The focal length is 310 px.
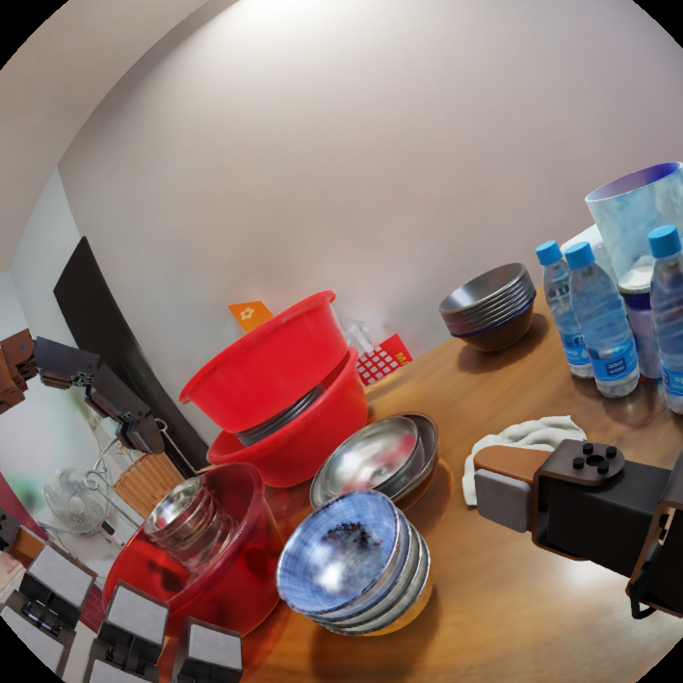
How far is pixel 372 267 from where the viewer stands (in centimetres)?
110.7

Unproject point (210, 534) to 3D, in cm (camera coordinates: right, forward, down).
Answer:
(-17.8, 32.9, 25.8)

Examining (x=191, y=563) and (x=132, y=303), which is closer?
(x=191, y=563)

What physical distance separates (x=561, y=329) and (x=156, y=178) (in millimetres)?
1580

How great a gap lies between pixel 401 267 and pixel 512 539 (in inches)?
39.36

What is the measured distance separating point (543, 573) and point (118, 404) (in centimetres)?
38.3

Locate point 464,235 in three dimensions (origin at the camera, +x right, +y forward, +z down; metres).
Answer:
(0.455, 1.024, -0.394)

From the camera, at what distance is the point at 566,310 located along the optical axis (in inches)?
11.34

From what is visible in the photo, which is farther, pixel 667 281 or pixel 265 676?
pixel 265 676

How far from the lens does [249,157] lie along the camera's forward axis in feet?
3.427

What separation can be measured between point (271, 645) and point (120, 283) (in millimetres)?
1635

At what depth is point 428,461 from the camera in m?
0.293

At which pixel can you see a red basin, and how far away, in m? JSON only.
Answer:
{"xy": [290, 363], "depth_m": 0.491}

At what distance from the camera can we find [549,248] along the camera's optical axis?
0.921ft

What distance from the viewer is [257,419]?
0.511 meters

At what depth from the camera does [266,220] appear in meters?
1.109

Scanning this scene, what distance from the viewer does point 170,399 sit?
138.5cm

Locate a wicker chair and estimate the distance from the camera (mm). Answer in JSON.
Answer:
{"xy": [157, 475], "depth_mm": 918}

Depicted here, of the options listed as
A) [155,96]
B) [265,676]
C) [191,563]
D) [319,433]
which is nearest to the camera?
[265,676]
